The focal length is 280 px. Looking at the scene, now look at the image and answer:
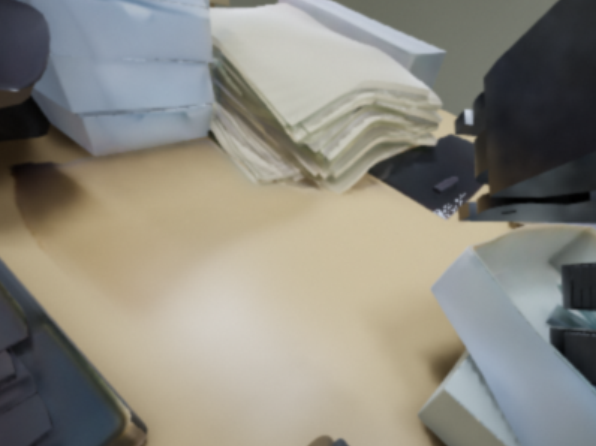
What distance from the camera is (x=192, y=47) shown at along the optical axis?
13.52 inches

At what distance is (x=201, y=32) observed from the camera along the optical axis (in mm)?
342

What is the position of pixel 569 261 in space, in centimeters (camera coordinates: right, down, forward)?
(21.8, 3.0, 16.9)

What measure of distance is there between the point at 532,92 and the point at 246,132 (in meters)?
0.349

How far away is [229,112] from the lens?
0.388m

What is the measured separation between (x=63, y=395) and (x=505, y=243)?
0.770ft

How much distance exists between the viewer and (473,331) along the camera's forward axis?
4.75 inches

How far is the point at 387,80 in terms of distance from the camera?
36.7 cm

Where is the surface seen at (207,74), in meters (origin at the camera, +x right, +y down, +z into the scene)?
(-0.077, -0.144, 0.364)

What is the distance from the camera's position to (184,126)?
0.372 meters

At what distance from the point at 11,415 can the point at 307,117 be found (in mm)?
295

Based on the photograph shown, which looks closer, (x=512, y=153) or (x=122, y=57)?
(x=512, y=153)

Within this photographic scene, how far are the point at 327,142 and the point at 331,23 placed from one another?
51.4cm

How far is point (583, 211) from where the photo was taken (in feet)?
0.158

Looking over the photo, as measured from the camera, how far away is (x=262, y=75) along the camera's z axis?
0.345 meters
